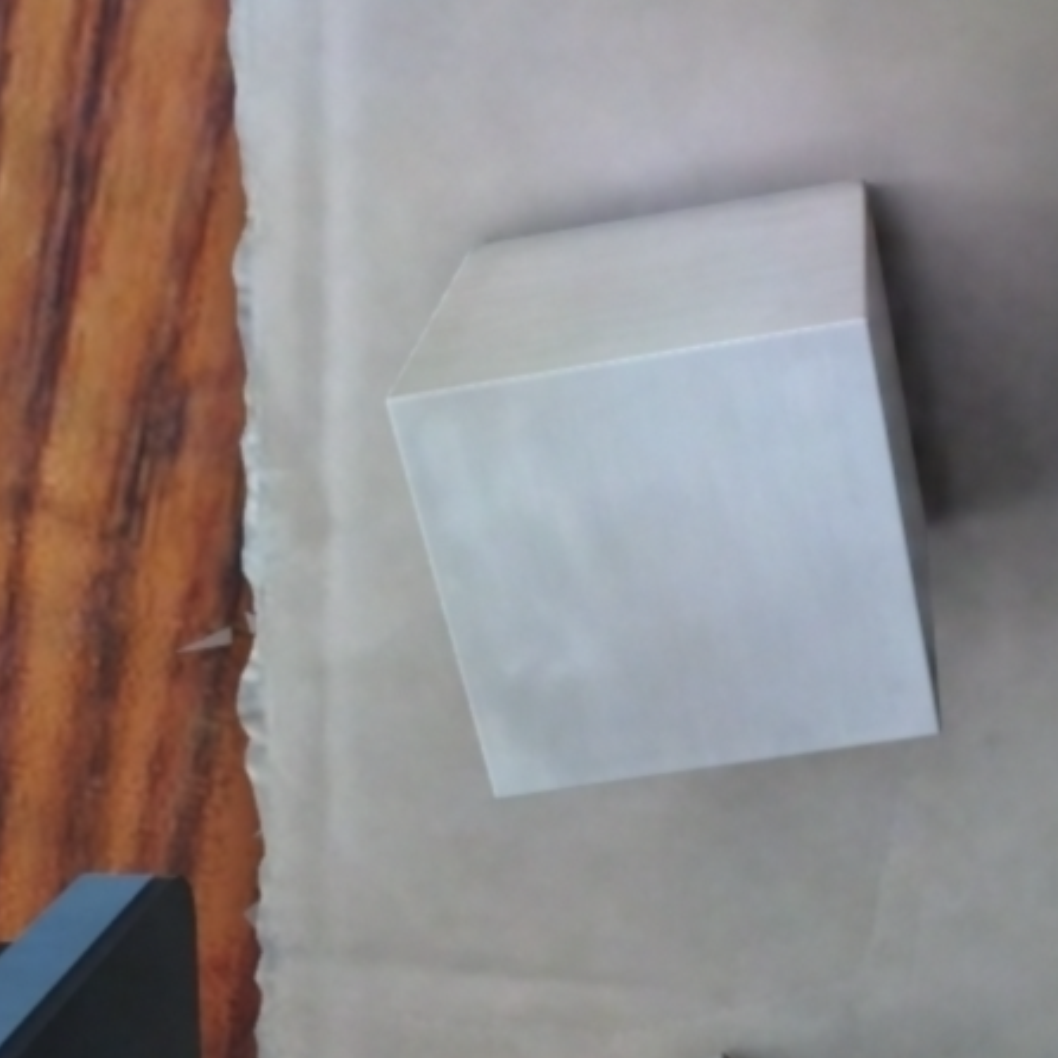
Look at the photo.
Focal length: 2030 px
Operator: Quick check: width of the wooden block at (568, 394)? Report lengths in mm.
Robot: 62
Operator: How far does the camera sit from the wooden block at (568, 394)? Report lengths in mm.
Robot: 244
